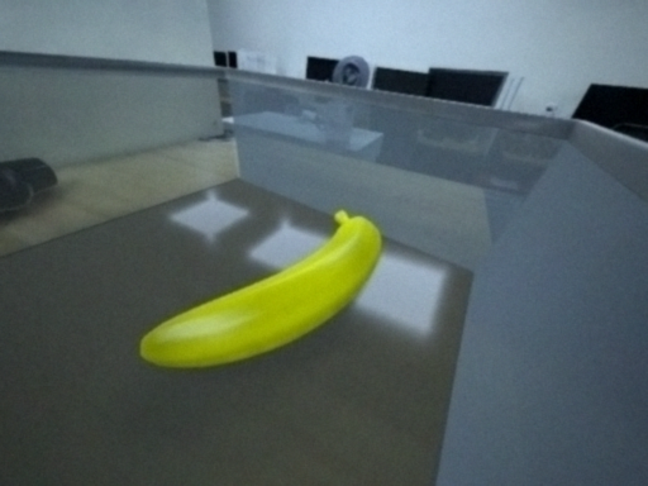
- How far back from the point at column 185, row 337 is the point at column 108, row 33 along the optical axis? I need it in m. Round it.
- The point at column 108, row 33 sits deeper in the scene than the point at column 185, row 337, by 0.18 m.
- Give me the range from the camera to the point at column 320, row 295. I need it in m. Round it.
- Along the camera's viewing axis, the point at column 320, row 295 is 0.12 m out.
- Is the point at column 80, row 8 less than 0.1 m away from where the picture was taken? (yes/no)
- No.
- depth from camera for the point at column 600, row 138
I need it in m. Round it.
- Relative to the camera, the point at column 600, row 138 sits at a depth of 0.09 m.
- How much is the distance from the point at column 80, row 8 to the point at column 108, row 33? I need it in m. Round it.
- The actual distance between the point at column 80, row 8 and the point at column 108, row 33 is close to 0.03 m.
